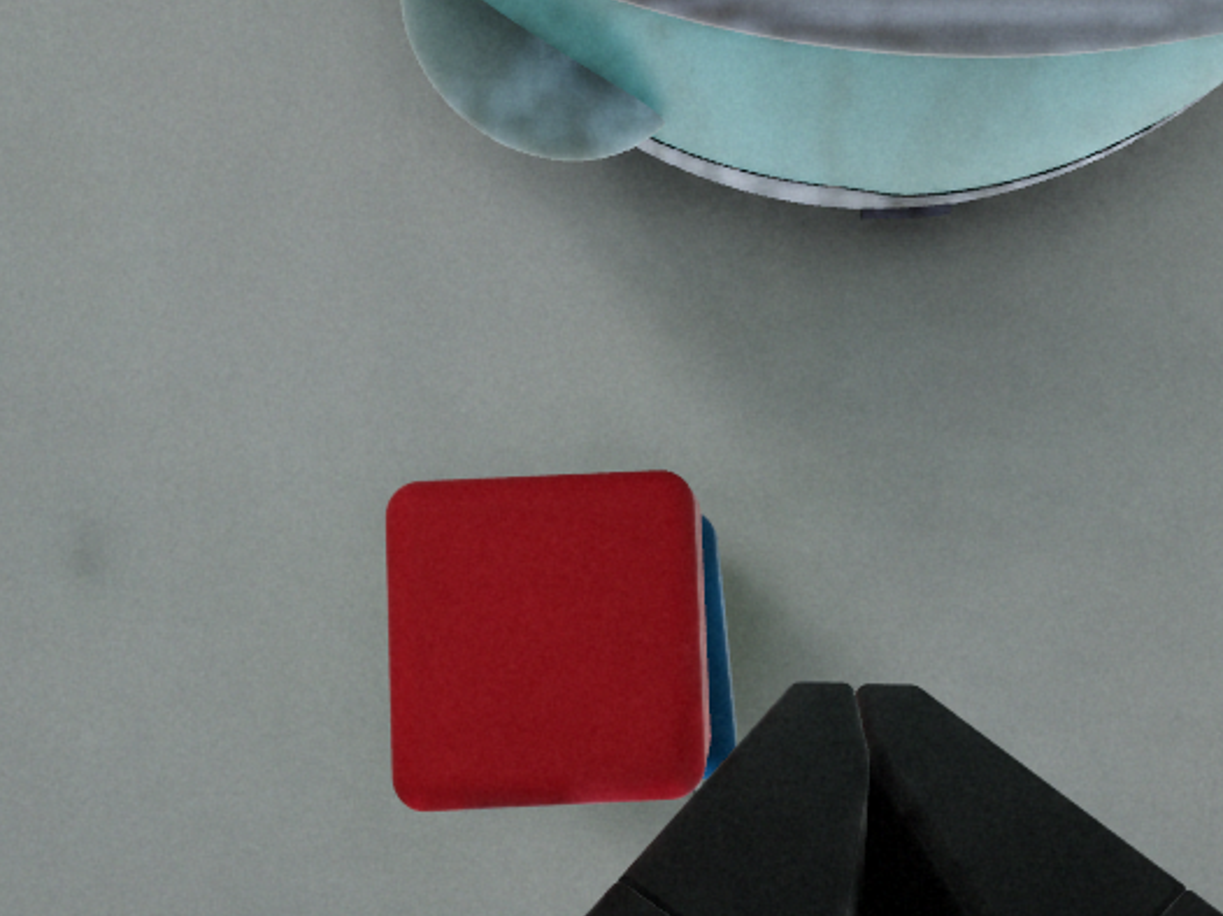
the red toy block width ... 1.0 inches.
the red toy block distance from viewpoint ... 5.2 inches.
